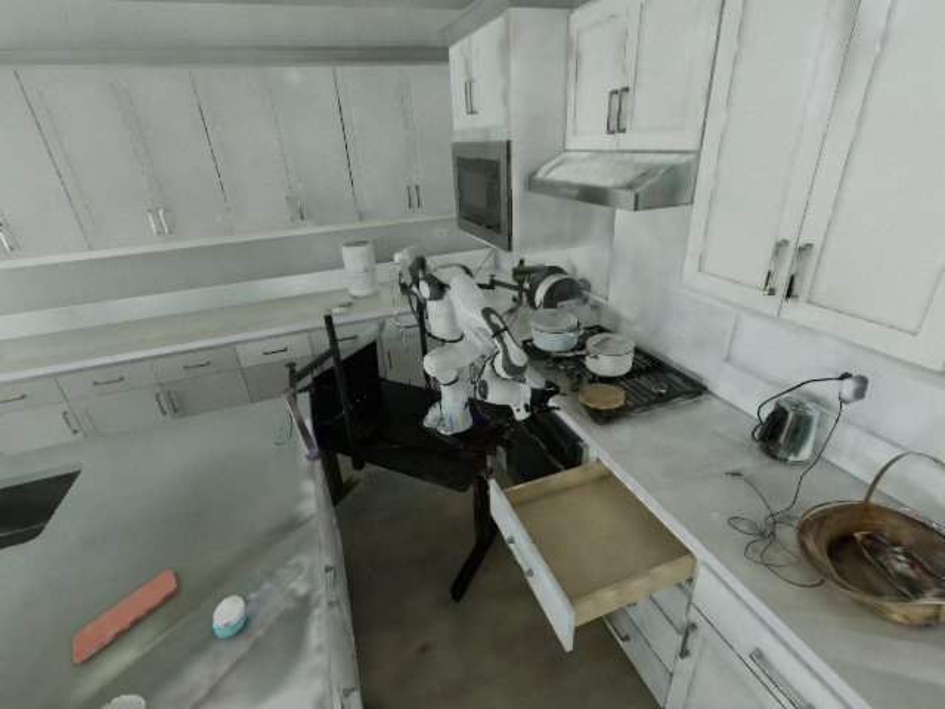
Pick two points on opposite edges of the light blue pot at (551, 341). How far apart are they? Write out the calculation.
Actual size ~ 24.3 cm
Edge pixels: (533, 341), (583, 333)
Size in the image = sqrt((583 - 533)**2 + (341 - 333)**2) = 51 px
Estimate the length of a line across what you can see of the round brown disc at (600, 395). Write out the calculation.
Actual size ~ 17.7 cm
Edge pixels: (578, 395), (624, 395)
Size in the image = 624 - 578 = 46 px
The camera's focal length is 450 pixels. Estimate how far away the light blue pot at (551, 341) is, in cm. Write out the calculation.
Depth = focal length * actual size / size in the image = 450 * 24.3 / 51 = 214.4 cm
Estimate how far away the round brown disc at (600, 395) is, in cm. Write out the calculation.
Depth = focal length * actual size / size in the image = 450 * 17.7 / 46 = 173.2 cm
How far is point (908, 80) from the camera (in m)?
0.873
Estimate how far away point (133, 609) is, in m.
1.101
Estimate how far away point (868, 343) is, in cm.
102.0
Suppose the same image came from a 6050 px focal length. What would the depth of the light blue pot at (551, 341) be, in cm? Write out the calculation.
Depth = focal length * actual size / size in the image = 6050 * 24.3 / 51 = 2882.6 cm
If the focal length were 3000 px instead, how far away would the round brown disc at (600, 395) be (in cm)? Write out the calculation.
Depth = focal length * actual size / size in the image = 3000 * 17.7 / 46 = 1154.3 cm
